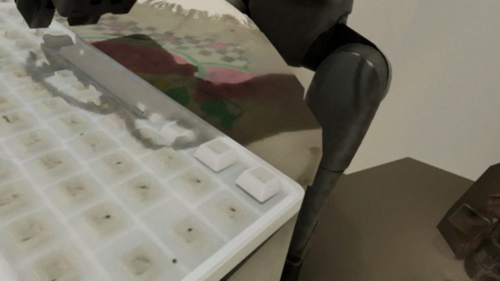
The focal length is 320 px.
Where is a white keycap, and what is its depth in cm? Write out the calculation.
Position in the image: (214, 154)
Endpoints: (202, 143), (231, 164)
Apparent size = sqrt((231 - 202)^2 + (164 - 143)^2) = 36 px
Real size ≈ 1.7 cm
Depth = focal length * real size / apparent size = 320 * 1.7 / 36 = 15.1 cm
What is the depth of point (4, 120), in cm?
15.1
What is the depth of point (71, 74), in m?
0.202
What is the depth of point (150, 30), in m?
0.294
